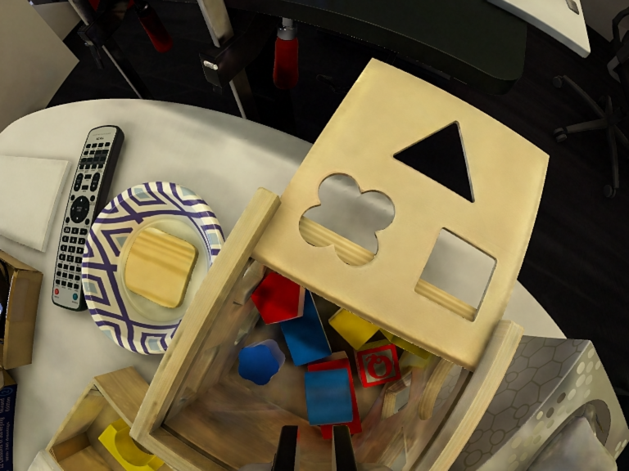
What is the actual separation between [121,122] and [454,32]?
0.355m

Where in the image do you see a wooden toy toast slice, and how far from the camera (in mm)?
(145, 271), 258 mm

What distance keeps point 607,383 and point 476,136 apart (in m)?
0.175

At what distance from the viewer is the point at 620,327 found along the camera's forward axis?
0.912 meters

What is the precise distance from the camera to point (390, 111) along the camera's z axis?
154 mm

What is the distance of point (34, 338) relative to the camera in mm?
255

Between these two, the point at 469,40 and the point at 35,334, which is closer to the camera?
the point at 469,40

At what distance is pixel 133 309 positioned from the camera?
0.256 metres

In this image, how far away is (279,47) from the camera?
0.264 metres

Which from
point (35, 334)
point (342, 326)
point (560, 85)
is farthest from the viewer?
point (560, 85)

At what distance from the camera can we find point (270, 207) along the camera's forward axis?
0.132 m

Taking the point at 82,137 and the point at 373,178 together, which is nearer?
the point at 373,178

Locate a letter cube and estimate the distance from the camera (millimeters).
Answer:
(383, 365), 214 millimeters

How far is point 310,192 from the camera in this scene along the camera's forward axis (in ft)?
0.478

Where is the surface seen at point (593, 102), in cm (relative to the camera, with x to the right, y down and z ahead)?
(138.9, -66.3, 100.9)

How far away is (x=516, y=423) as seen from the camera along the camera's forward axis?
0.120m

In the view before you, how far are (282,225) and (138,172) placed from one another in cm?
23.7

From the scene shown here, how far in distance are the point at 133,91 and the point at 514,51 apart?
156.8cm

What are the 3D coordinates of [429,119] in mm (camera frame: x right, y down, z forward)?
(62, -63, 153)

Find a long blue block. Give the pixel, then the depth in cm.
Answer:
[299, 331], 22.0 cm

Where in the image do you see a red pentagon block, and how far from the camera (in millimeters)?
[282,298], 180 millimeters

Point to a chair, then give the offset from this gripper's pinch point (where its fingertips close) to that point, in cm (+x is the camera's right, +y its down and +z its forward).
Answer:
[620, 64], offset (121.2, -76.7, 55.4)
